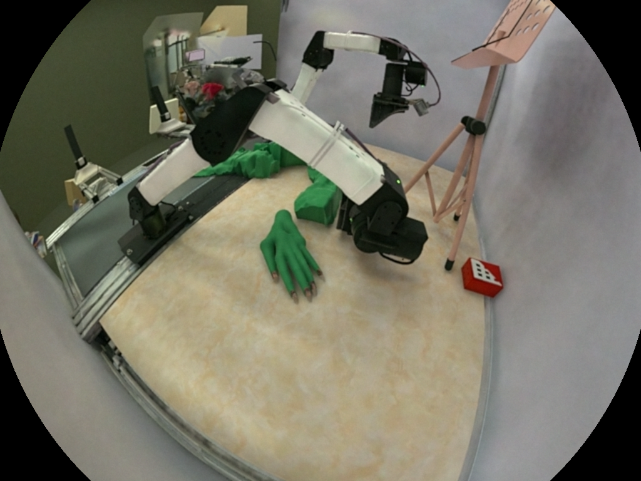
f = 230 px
Prompt: What distance separates the spot at pixel (210, 223) from the camera?
Response: About 0.523 m.

Prompt: Distance from camera: which is greater, the red box seen at (488, 279) or the pink music stand seen at (494, 55)?
Response: The red box is further.

Prompt: the camera and the spot at pixel (578, 255) less than 0.096 m apart?
Response: nope

Prompt: Can you tell how far the spot at pixel (192, 302) is from the camera?
Response: Depth: 0.368 m.

